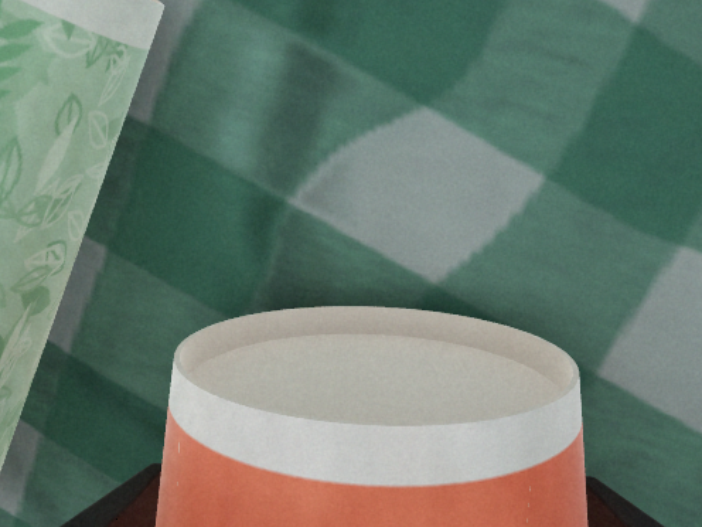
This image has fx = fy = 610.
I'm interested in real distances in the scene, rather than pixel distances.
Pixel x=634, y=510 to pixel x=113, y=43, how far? 104 millimetres
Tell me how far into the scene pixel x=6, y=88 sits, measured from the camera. 80 millimetres
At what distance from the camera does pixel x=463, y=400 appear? 88 millimetres
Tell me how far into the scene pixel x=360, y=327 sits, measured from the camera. 123 millimetres
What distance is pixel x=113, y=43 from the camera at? 90 millimetres
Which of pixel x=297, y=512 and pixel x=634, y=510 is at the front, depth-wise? pixel x=297, y=512
